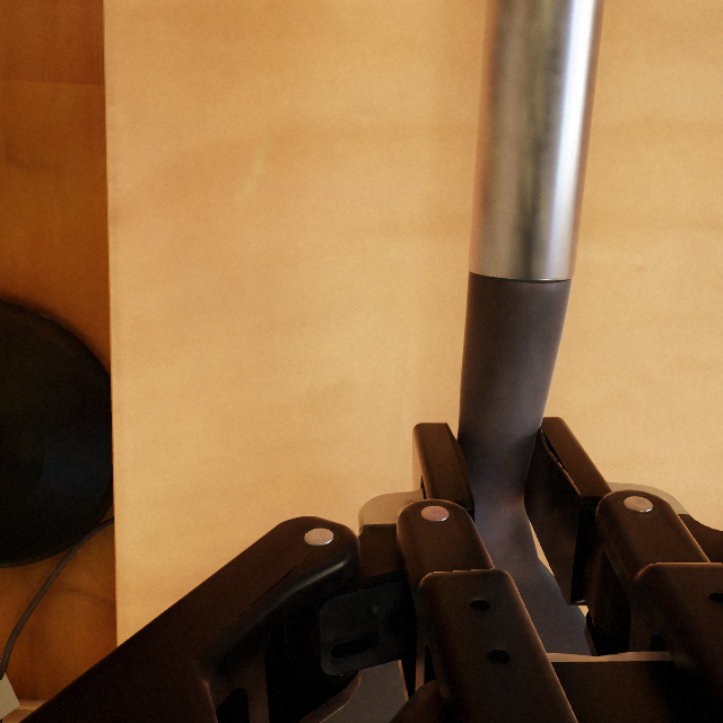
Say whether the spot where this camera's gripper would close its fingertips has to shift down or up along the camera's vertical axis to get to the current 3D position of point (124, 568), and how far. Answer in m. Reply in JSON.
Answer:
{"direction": "down", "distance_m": 0.037}

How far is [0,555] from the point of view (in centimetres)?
101.1

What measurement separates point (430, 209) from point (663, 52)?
2.62 inches

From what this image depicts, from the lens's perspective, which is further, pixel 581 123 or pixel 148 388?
pixel 148 388

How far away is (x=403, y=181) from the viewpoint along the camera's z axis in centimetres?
20.0

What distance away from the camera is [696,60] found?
195mm

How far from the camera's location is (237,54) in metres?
0.19

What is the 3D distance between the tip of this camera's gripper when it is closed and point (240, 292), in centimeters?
7.8

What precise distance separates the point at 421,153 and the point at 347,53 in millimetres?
29

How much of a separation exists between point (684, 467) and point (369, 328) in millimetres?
98

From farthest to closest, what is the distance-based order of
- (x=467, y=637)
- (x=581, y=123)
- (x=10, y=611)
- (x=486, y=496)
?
1. (x=10, y=611)
2. (x=486, y=496)
3. (x=581, y=123)
4. (x=467, y=637)

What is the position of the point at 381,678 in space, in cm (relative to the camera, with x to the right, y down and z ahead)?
(0.5, 7.5, 19.0)

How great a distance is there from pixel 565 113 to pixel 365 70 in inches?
2.81

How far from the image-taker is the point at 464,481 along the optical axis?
0.462ft

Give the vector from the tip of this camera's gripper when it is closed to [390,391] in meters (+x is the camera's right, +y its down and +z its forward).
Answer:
(-0.019, -0.013, 0.045)

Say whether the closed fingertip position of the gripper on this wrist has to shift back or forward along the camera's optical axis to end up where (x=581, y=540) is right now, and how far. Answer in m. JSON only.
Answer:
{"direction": "back", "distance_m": 0.036}

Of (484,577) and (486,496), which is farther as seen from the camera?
(486,496)

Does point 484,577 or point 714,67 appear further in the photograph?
point 714,67

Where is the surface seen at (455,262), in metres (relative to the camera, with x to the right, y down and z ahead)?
(0.024, -0.025, 0.207)

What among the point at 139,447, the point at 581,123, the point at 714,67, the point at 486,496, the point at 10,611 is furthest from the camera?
the point at 10,611

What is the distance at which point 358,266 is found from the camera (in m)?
0.21

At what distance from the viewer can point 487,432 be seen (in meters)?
0.16

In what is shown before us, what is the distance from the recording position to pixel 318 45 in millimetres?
190

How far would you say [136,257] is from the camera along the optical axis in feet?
0.67

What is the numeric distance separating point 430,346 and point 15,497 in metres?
0.89

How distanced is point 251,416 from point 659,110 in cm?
12.9

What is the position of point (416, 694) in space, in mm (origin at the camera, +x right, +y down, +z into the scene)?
(6, 39, 96)
